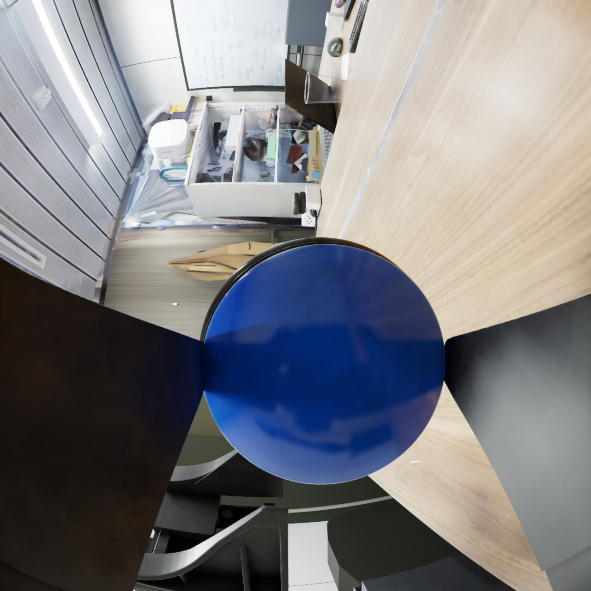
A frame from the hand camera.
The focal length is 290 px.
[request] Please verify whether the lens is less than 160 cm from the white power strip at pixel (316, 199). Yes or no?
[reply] yes
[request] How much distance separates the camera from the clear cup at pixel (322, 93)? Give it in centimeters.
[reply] 61.1 cm
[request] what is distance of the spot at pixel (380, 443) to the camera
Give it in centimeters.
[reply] 7.1 cm
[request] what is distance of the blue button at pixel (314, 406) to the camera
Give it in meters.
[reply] 0.069 m
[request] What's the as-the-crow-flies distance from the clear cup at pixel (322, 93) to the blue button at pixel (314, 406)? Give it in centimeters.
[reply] 76.0 cm
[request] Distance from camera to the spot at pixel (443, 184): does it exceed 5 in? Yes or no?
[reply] yes
